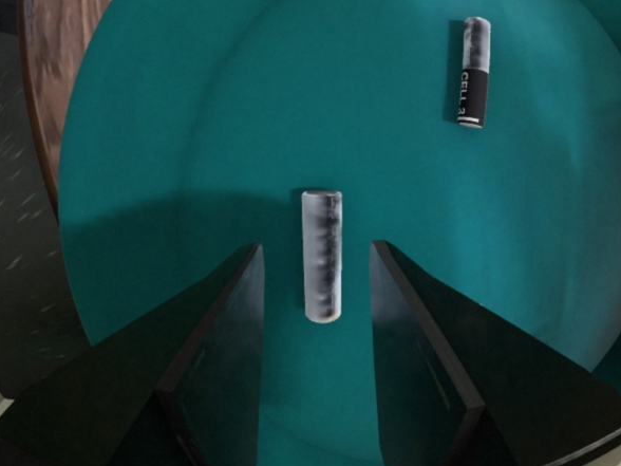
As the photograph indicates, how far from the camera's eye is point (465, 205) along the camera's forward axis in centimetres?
11.6

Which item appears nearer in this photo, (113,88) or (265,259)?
(113,88)

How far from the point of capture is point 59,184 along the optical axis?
78 mm

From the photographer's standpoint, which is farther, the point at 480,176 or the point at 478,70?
the point at 480,176

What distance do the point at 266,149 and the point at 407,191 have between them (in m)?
0.055

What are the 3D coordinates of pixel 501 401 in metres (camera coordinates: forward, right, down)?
(0.030, 0.024, 0.021)

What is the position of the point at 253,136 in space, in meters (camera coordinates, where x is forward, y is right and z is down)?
(0.109, -0.021, -0.035)

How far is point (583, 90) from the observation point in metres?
0.100

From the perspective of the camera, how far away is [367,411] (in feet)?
0.473

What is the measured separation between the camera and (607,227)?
0.118 metres

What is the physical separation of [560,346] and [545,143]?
0.393 ft

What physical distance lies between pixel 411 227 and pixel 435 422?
88mm

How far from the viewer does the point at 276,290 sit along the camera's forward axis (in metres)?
0.125

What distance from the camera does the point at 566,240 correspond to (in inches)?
4.73

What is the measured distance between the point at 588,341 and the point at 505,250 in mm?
112

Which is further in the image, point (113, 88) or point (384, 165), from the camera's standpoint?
point (384, 165)

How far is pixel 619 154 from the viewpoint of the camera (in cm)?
10.7
